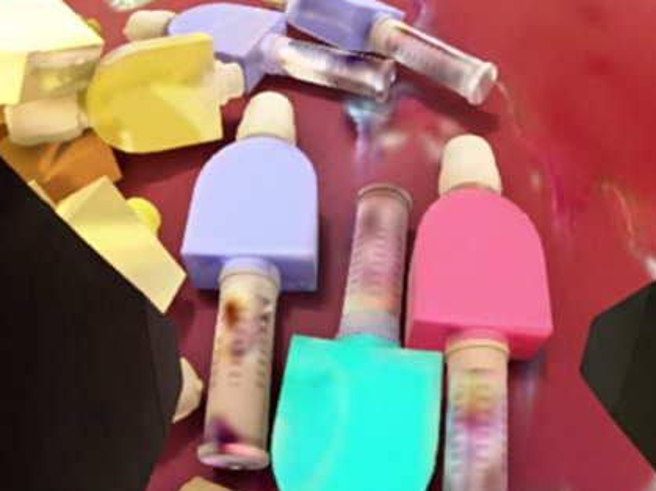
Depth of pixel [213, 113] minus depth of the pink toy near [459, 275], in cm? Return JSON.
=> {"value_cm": 5.7}
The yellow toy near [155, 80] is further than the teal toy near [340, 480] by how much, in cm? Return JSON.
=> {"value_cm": 7.8}
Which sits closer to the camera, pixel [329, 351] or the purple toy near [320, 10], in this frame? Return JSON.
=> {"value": "pixel [329, 351]"}
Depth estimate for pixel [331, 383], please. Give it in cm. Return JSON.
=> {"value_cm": 16.4}
